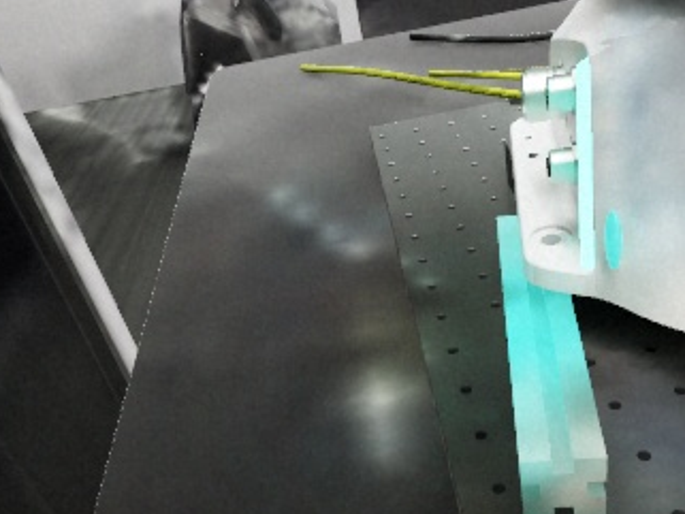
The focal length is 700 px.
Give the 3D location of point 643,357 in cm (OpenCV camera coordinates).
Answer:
(11.9, 3.9, 26.3)

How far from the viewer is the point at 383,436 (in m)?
0.275

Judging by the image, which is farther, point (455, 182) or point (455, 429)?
point (455, 182)

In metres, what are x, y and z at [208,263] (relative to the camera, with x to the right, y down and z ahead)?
(-0.079, 0.004, 0.427)

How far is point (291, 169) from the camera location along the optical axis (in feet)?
1.723

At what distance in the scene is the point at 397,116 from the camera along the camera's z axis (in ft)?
1.897

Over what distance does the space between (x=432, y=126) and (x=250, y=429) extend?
0.291 m

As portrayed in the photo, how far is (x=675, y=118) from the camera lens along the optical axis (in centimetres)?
20.6

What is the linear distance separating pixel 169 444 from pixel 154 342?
0.264ft

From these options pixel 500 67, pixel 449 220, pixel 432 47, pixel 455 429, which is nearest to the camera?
pixel 455 429

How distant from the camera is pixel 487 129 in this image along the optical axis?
48.7 centimetres

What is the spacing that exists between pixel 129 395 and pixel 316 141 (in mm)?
289

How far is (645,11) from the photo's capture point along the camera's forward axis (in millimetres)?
206

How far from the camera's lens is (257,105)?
670 millimetres

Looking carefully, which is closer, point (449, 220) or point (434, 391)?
point (434, 391)

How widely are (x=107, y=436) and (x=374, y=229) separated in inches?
49.32

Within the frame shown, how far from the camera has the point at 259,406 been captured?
307 mm

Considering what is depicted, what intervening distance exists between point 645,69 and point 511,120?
28.9cm

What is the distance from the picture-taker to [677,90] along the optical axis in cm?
20.2

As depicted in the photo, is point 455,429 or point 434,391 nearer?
point 455,429

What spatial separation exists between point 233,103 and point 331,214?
0.282 meters

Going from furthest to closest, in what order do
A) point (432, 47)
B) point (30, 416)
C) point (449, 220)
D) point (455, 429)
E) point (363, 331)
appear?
point (30, 416) > point (432, 47) > point (449, 220) > point (363, 331) > point (455, 429)

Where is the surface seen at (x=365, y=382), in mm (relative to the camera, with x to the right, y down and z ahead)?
(11, 56, 305)
